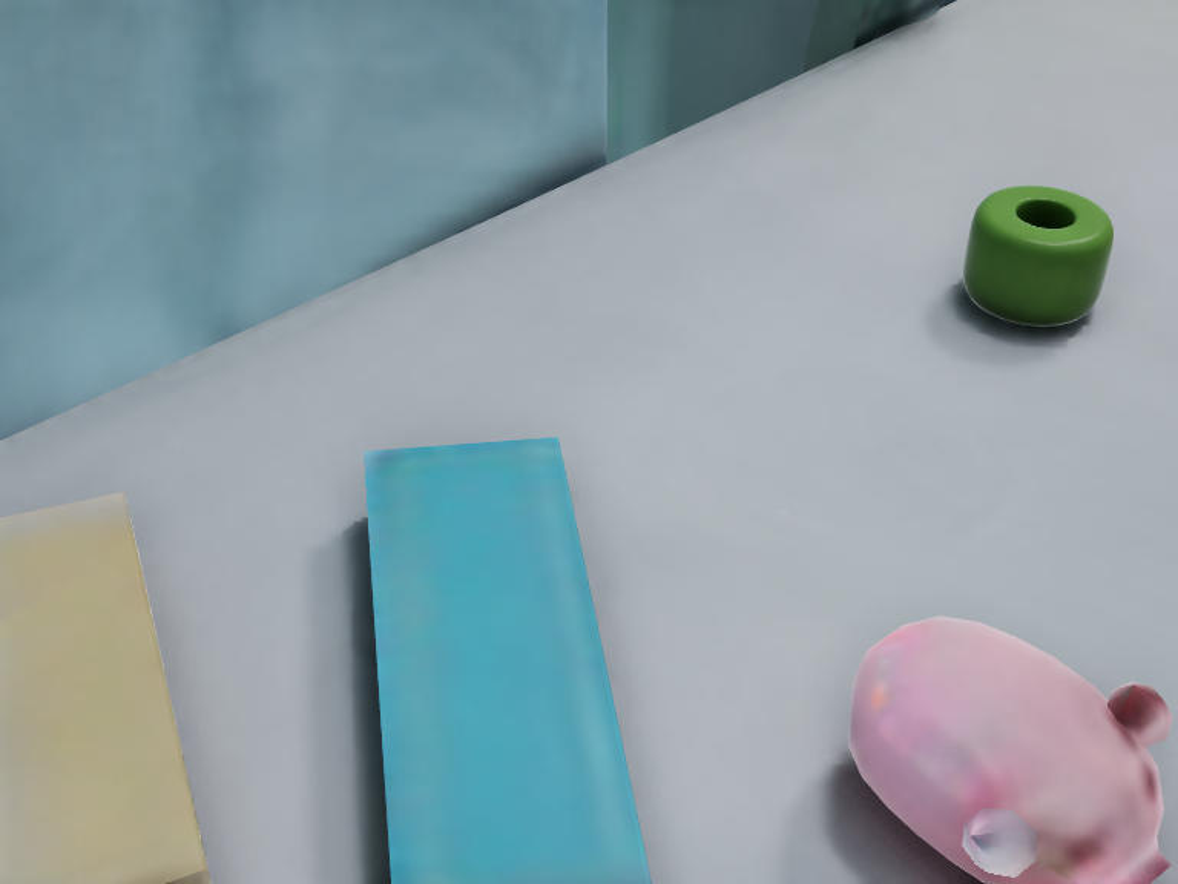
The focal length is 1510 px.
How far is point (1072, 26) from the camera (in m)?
0.427
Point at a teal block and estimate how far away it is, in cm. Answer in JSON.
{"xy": [516, 800], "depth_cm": 19.2}
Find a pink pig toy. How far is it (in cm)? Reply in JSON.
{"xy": [947, 706], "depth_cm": 19.1}
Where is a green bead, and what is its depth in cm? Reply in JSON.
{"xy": [1025, 281], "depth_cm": 29.6}
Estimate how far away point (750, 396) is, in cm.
28.5
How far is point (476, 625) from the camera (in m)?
0.217
